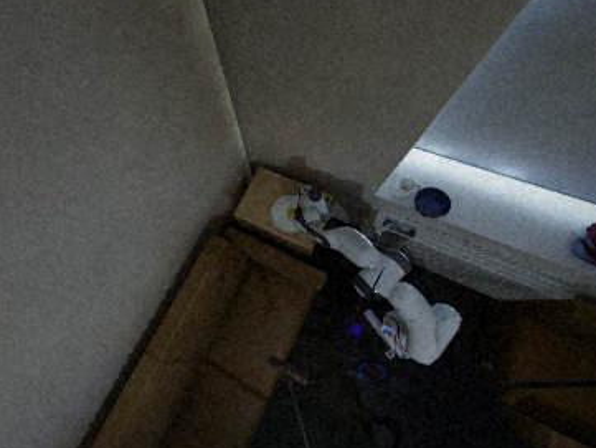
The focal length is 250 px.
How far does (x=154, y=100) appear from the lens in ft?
2.721

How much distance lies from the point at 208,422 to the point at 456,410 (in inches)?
53.46

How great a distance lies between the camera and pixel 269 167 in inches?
75.58

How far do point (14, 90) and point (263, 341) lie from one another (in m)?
1.686

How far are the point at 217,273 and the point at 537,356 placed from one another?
6.389ft

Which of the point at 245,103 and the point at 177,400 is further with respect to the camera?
the point at 177,400

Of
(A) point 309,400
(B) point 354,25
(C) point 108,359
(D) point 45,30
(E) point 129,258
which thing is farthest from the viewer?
(A) point 309,400

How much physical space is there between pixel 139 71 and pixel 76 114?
0.854 feet

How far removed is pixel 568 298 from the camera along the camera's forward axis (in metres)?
1.733

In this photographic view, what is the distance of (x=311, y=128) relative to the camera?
52.17 inches

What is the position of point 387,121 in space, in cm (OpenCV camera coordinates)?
(33.9, -42.9, 112.2)

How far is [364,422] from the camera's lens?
1997 millimetres

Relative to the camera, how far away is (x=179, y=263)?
5.040ft

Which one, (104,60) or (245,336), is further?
(245,336)

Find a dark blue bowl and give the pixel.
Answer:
[430, 197]

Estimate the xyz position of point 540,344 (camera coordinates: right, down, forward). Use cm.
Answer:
(137.2, 70.7, 181.6)

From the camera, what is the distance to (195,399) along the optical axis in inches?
60.42

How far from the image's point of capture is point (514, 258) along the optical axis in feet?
5.789
